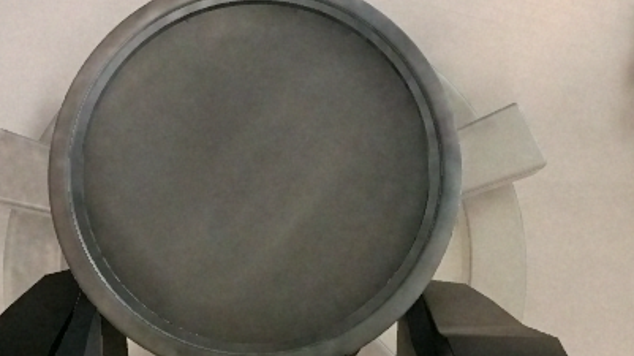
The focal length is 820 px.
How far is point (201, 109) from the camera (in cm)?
13.5
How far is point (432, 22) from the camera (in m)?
0.234
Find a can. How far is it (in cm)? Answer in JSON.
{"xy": [275, 127], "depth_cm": 13.4}
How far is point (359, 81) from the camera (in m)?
0.137
